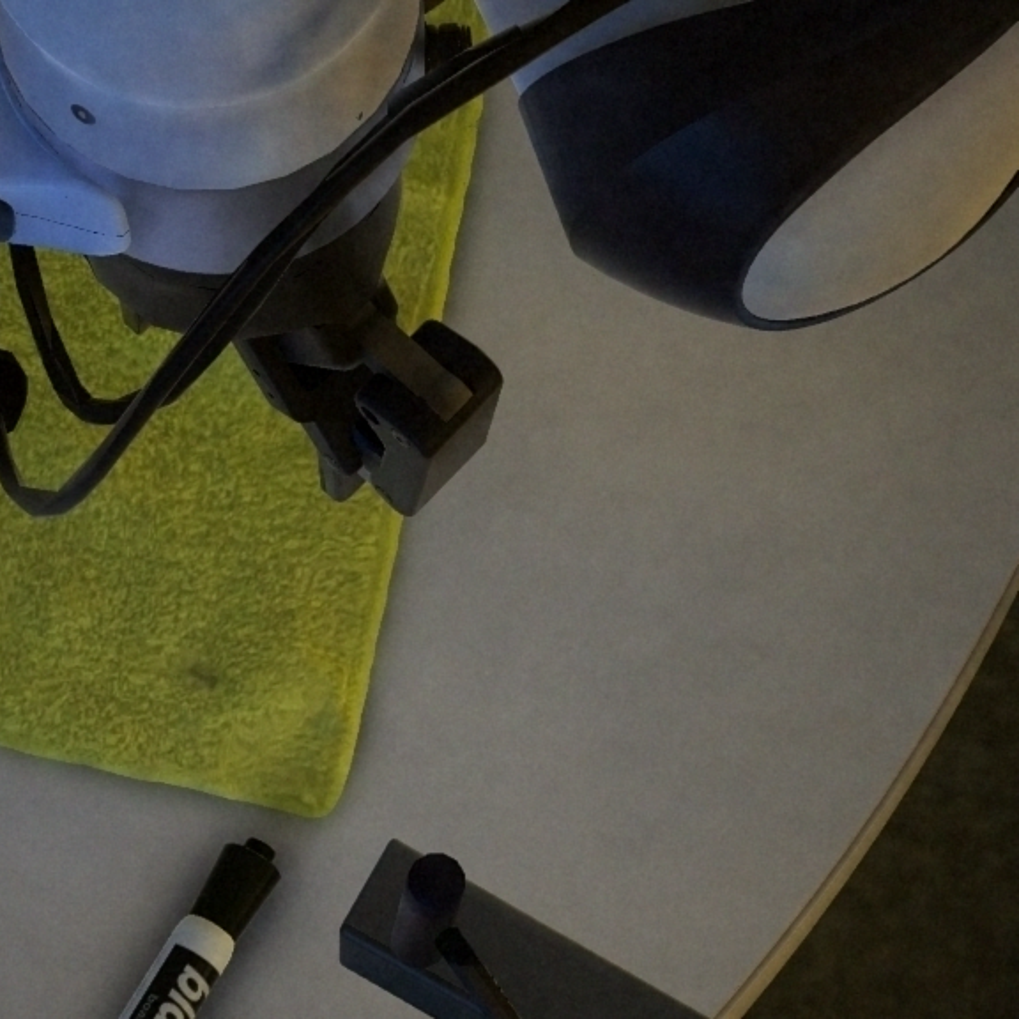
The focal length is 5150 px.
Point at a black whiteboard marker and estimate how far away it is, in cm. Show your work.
Location: (184, 980)
Edge pixels: (154, 963), (206, 996)
Apparent size = sqrt((206 - 154)**2 + (996 - 963)**2) = 62 px
Actual size ~ 1.7 cm
Distance = focal length * actual size / apparent size = 5150 * 1.7 / 62 = 141.2 cm
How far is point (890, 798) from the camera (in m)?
1.43
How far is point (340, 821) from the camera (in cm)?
142.6
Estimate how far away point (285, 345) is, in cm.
116.7
